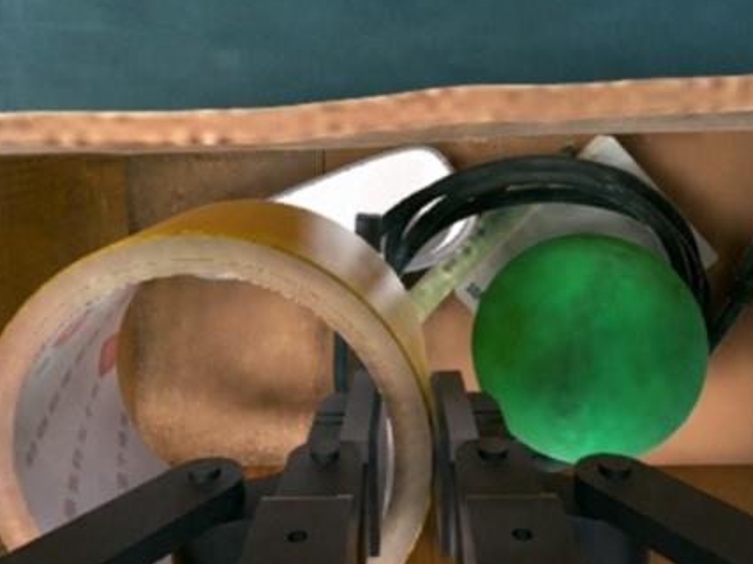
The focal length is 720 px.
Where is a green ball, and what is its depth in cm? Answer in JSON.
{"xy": [589, 332], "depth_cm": 17.1}
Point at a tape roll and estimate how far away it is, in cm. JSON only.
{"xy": [32, 436], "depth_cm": 14.8}
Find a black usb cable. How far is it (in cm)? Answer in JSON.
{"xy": [665, 214], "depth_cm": 21.7}
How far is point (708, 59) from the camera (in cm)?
23.7
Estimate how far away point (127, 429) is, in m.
0.190
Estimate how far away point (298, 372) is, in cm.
24.9
